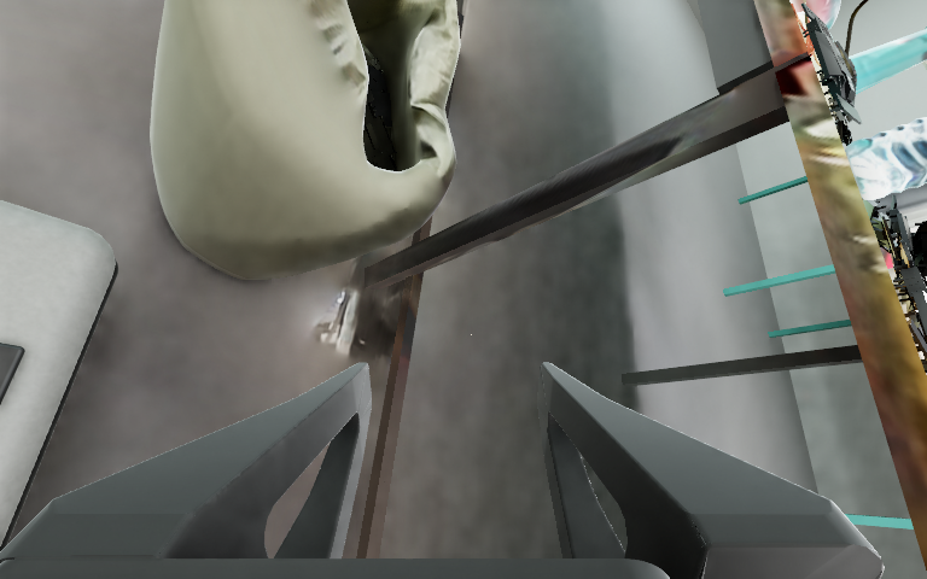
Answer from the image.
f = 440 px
| the flat black component at pixel (920, 291) distance from fingertips | 13 inches |
| point (296, 126) distance from fingertips | 13 inches |
| point (443, 126) distance from fingertips | 17 inches |
| point (863, 335) distance from fingertips | 12 inches |
